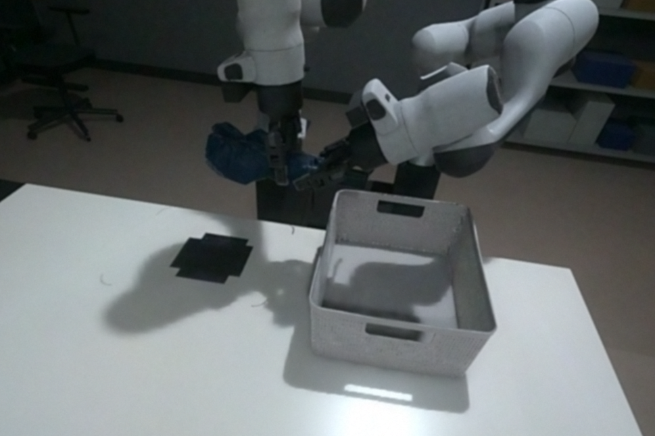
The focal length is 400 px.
What's the grey container's width (inches)?

Roughly 11 inches.

